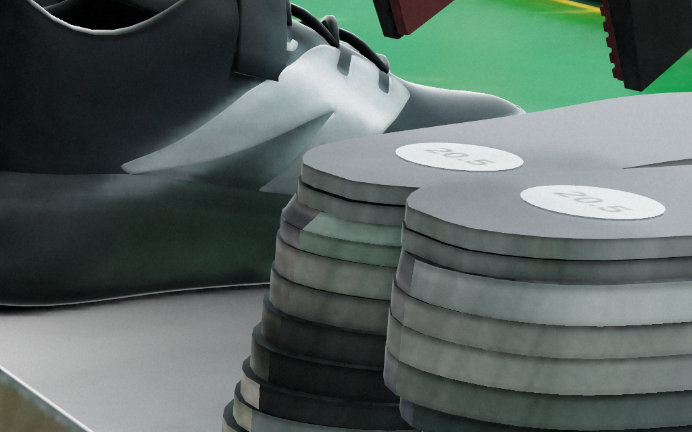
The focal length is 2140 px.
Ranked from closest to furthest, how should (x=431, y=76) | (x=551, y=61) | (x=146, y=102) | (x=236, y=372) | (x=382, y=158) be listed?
(x=382, y=158)
(x=236, y=372)
(x=146, y=102)
(x=431, y=76)
(x=551, y=61)

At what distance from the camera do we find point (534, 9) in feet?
5.196

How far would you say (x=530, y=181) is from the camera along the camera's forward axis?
442 mm

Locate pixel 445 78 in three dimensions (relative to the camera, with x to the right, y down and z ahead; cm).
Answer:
(5.9, -8.2, 127.5)

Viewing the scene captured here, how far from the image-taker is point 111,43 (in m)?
0.657

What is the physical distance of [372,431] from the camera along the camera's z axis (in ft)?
1.541

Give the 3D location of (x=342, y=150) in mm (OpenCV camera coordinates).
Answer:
(-1, -15, 489)

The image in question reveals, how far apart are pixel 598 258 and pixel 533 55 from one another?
99.1cm

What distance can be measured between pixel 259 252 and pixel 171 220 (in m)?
0.034

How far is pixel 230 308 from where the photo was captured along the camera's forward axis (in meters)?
0.674

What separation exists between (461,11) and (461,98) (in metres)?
0.805

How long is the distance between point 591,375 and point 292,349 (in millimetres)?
93

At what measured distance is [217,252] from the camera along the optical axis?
68.5cm

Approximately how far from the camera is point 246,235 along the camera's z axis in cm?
68.9

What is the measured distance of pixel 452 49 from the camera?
1381mm

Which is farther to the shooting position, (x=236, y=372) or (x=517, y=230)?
(x=236, y=372)

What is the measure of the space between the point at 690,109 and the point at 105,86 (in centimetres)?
18.6

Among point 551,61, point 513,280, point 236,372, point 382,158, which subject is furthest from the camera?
point 551,61

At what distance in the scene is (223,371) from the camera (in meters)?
0.612

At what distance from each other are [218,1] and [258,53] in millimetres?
21

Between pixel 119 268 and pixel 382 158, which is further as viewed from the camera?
pixel 119 268

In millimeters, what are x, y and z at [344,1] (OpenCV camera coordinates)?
(-1, -157, 1564)
